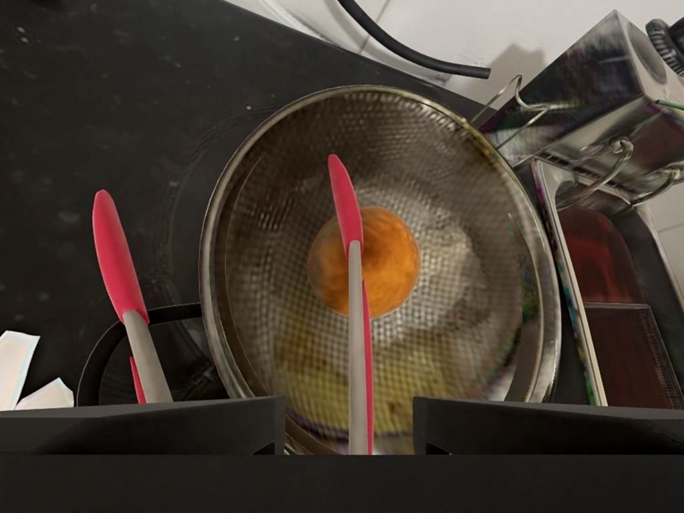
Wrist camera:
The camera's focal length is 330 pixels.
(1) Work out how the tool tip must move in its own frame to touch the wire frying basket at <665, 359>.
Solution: right: 29.3 cm, then down: 4.6 cm, then forward: 20.7 cm
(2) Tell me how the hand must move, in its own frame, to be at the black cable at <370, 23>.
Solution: right: 2.7 cm, then up: 29.0 cm, then forward: 24.8 cm
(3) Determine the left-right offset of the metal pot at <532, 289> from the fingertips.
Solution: right: 14.9 cm
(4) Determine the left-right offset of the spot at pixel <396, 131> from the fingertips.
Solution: right: 4.0 cm
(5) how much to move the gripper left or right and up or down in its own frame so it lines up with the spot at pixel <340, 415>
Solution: left: 0.3 cm, then down: 5.0 cm
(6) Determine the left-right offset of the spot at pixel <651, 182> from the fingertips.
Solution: right: 31.6 cm
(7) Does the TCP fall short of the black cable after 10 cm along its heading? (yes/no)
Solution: yes
